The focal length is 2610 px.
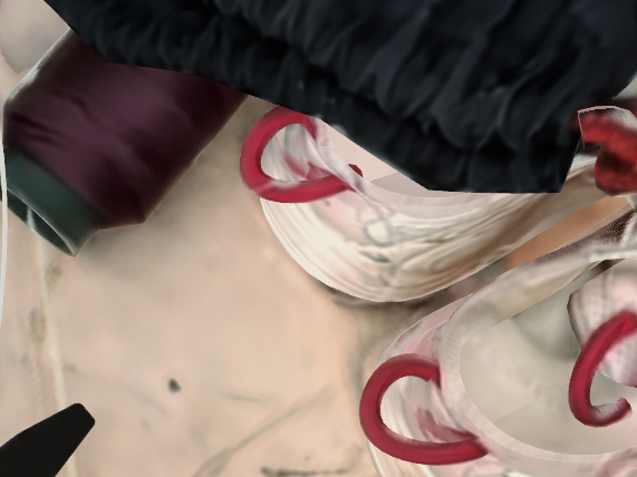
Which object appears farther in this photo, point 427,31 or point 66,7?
point 66,7

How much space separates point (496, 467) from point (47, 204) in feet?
0.422

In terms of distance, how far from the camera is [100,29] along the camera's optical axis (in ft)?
2.052

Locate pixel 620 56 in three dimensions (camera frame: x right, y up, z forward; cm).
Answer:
(7.0, 4.2, 60.2)

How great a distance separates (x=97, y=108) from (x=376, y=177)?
0.071m

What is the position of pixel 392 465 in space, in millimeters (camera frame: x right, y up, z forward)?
(18, -55, 637)

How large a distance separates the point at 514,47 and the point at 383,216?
0.057 metres

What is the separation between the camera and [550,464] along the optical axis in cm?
60.4

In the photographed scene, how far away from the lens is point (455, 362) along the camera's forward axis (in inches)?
23.75

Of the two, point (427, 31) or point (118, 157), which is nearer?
point (427, 31)

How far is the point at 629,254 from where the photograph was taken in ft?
1.998

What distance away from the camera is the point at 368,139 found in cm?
60.0

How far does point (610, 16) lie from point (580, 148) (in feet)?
0.117

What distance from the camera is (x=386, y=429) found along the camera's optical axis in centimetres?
59.5

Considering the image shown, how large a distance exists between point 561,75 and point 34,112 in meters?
0.132

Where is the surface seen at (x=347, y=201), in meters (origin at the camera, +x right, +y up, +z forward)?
(0.007, 0.009, 0.624)

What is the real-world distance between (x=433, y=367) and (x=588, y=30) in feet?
0.280

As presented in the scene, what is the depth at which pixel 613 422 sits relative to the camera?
60.8 cm

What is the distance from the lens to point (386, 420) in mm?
634

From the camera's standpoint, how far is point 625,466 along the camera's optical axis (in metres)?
0.606
